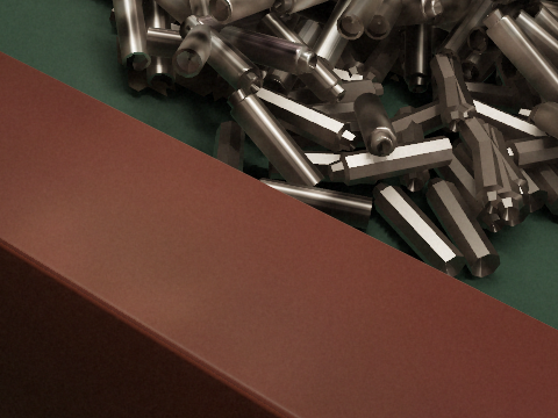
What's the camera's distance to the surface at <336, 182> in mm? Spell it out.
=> one hundred sixty-four millimetres
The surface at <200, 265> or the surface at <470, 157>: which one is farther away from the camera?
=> the surface at <470, 157>
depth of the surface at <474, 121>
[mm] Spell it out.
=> one hundred sixty-seven millimetres
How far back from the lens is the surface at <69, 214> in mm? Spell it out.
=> ninety-three millimetres
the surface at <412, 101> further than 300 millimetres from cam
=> no
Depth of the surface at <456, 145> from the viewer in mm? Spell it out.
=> one hundred seventy-one millimetres
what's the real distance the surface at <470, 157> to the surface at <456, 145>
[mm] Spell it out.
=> five millimetres
